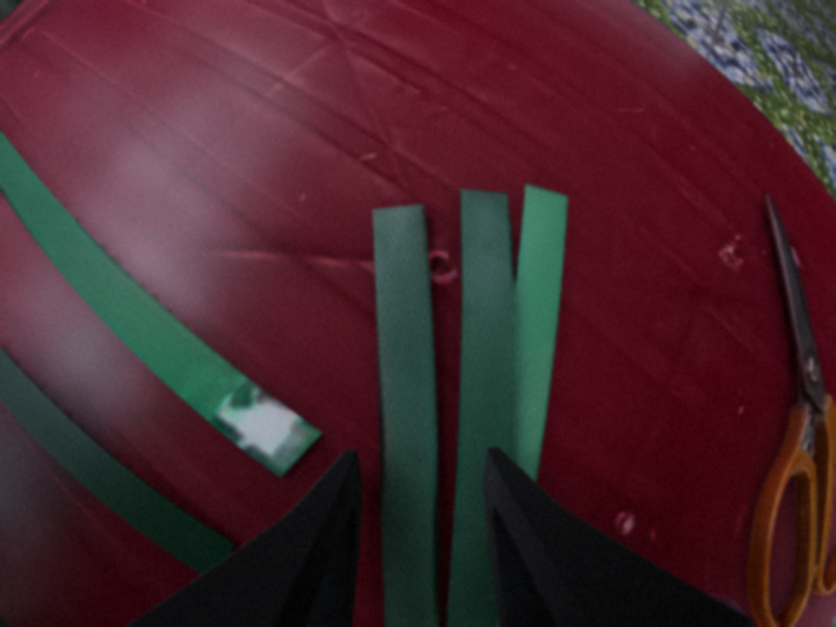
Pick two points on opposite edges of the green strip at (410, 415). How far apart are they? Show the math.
Actual size ≈ 1.6 cm
Edges: (378, 416), (435, 415)
Size in pixels = √((435 − 378)² + (416 − 415)²) = 57 px
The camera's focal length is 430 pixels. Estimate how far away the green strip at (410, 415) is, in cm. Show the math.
Distance from the camera = focal length × actual size / size in pixels = 430 × 1.6 / 57 = 12.1 cm
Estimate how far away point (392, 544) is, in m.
0.11
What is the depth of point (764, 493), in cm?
12.5
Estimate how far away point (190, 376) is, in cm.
11.1
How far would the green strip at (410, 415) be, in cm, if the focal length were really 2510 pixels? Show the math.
Distance from the camera = focal length × actual size / size in pixels = 2510 × 1.6 / 57 = 70.5 cm
